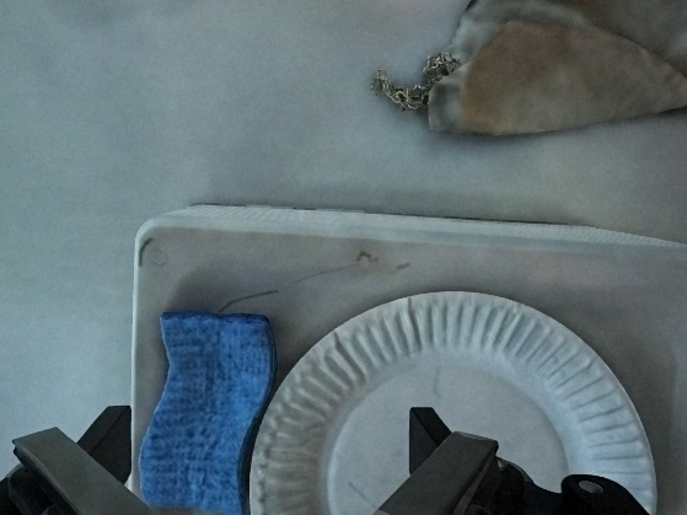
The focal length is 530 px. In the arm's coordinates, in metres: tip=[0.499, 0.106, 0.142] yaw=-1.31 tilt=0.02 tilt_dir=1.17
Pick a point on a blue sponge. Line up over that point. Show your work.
Blue sponge: pixel (216, 397)
Spot straight below the gripper: (277, 326)
Offset right in the picture ≈ -0.033 m
Offset up in the picture ≈ -0.036 m
Picture right, in the arm's axes = (cos(yaw), sin(yaw)) = (cos(-1.31), sin(-1.31)) = (0.258, -0.966)
Picture up, in the arm's axes = (-sin(yaw), cos(yaw)) = (0.966, 0.258)
Move = offset right × picture right + offset up × picture up = -0.033 × (0.258, -0.966) + (-0.036) × (0.966, 0.258) = (-0.043, 0.023) m
Target = tip + move = (0.499, 0.106) + (-0.043, 0.023) = (0.456, 0.129) m
Distance to move = √((-0.043)² + 0.023²) = 0.049 m
Lined up already (within 0.02 m)? 0.049 ≥ 0.02, so no
